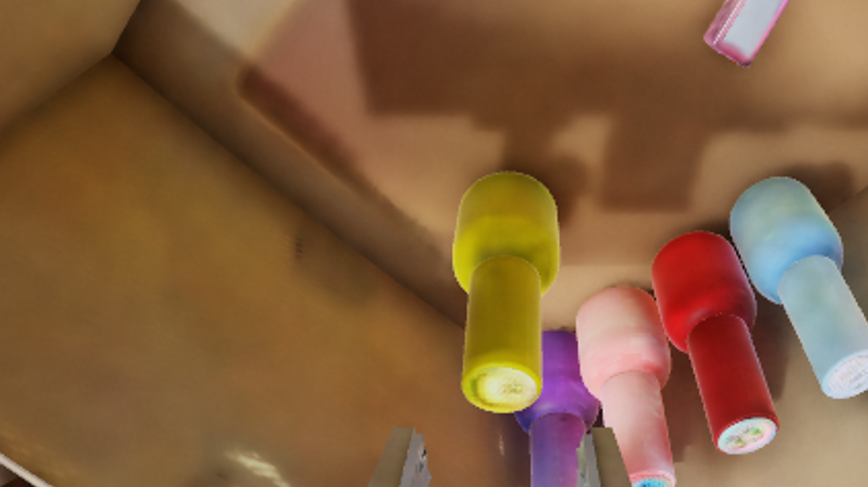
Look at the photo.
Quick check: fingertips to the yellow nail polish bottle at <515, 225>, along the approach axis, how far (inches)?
about 2.2 in
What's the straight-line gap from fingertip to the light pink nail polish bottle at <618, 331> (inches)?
about 3.2 in
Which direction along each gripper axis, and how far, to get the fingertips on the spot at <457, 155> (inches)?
0.6 in left, 2.0 in up, 3.2 in forward
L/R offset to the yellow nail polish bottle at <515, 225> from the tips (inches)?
0.1 in right
